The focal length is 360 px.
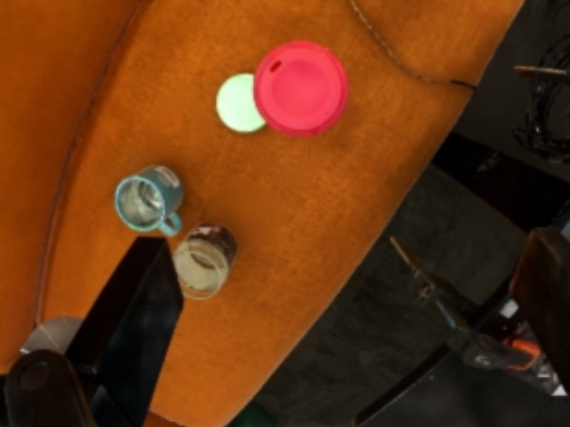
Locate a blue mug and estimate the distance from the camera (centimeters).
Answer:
[156,202], 55.4 centimeters

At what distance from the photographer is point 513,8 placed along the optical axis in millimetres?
443

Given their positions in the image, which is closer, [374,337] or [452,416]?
[452,416]

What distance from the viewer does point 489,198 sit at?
44.9cm

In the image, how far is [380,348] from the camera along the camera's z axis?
1219 millimetres

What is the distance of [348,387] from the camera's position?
1.301m

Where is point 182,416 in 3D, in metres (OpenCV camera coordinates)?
(-0.253, 0.495, 0.749)

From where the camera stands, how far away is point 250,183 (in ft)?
1.780

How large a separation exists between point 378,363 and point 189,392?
31.24 inches

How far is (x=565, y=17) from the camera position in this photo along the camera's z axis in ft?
2.491

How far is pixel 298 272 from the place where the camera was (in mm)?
599

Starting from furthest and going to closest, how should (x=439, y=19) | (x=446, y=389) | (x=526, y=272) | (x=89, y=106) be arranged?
(x=89, y=106)
(x=439, y=19)
(x=446, y=389)
(x=526, y=272)

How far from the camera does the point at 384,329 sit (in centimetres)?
118.5

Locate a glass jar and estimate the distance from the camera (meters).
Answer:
(204, 254), 0.471 meters

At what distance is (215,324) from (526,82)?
1.069 m

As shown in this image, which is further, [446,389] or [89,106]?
[89,106]

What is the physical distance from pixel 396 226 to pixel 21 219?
95.6cm

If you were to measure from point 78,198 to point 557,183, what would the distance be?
2.444 ft

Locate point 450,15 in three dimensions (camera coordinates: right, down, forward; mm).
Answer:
(247, -296, 437)
